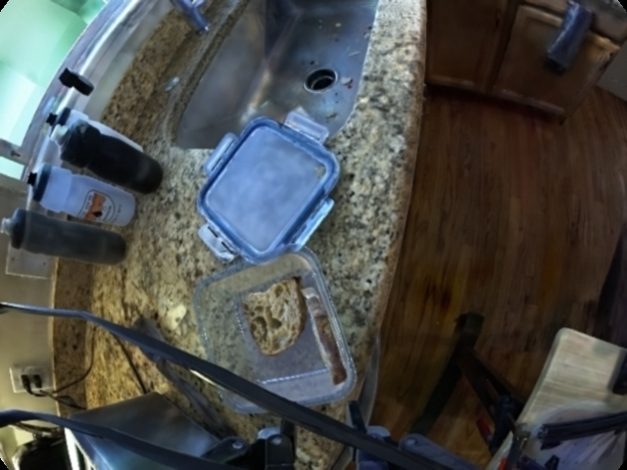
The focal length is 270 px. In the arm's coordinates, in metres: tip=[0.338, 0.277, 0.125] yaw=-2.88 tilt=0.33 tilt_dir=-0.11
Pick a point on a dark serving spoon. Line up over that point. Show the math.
Dark serving spoon: at (226, 432)
Where the gripper would land: (344, 379)
Error right in the image ≈ -0.181 m
Error up in the image ≈ -0.141 m
Image right, in the arm's axes = (cos(yaw), sin(yaw)) = (cos(-2.88), sin(-2.88)) = (-0.966, -0.259)
Image up, in the arm's axes = (-sin(yaw), cos(yaw)) = (0.259, -0.966)
Move = error right · image right + error up · image up = -0.181 · (-0.966, -0.259) + (-0.141) · (0.259, -0.966) = (0.138, 0.183) m
Goal = tip + move = (0.338, 0.277) + (0.138, 0.183) = (0.476, 0.460) m
Distance to move = √(0.138² + 0.183²) = 0.229 m
Lined up before moving (within 0.02 m)? 0.229 ≥ 0.02, so no
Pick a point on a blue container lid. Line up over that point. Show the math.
Blue container lid: at (253, 215)
Where the gripper would land: (344, 379)
Error right in the image ≈ -0.138 m
Error up in the image ≈ 0.174 m
Image right, in the arm's axes = (cos(yaw), sin(yaw)) = (cos(-2.88), sin(-2.88)) = (-0.966, -0.259)
Image up, in the arm's axes = (-sin(yaw), cos(yaw)) = (0.259, -0.966)
Move = error right · image right + error up · image up = -0.138 · (-0.966, -0.259) + 0.174 · (0.259, -0.966) = (0.178, -0.132) m
Goal = tip + move = (0.338, 0.277) + (0.178, -0.132) = (0.516, 0.145) m
Distance to move = √(0.178² + (-0.132)²) = 0.222 m
Lined up before moving (within 0.02 m)? 0.222 ≥ 0.02, so no
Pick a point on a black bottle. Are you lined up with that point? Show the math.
Black bottle: at (142, 177)
Where the gripper would land: (344, 379)
Error right in the image ≈ -0.349 m
Error up in the image ≈ 0.253 m
Image right, in the arm's axes = (cos(yaw), sin(yaw)) = (cos(-2.88), sin(-2.88)) = (-0.966, -0.259)
Image up, in the arm's axes = (-sin(yaw), cos(yaw)) = (0.259, -0.966)
Move = error right · image right + error up · image up = -0.349 · (-0.966, -0.259) + 0.253 · (0.259, -0.966) = (0.403, -0.154) m
Goal = tip + move = (0.338, 0.277) + (0.403, -0.154) = (0.741, 0.123) m
Distance to move = √(0.403² + (-0.154)²) = 0.431 m
Lined up (within 0.02 m)? 0.431 ≥ 0.02, so no
